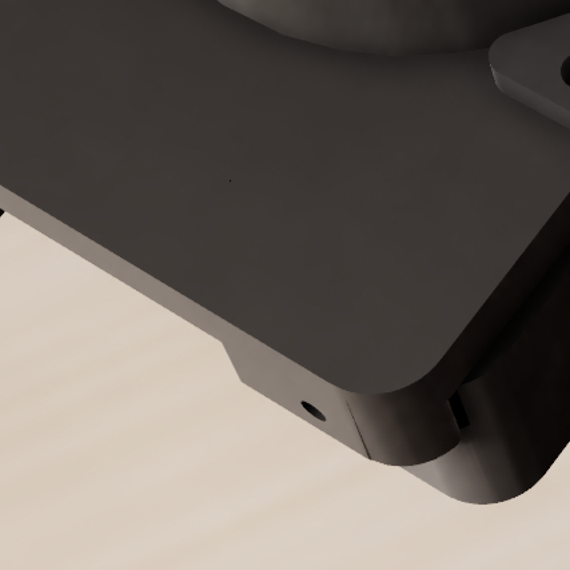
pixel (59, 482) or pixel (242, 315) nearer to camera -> pixel (242, 315)
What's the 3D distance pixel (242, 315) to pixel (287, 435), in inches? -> 5.6
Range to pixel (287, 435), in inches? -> 16.2
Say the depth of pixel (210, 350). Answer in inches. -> 16.4
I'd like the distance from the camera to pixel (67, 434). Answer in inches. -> 16.3
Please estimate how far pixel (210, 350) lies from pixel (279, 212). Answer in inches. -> 5.7
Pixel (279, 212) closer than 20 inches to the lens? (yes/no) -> yes
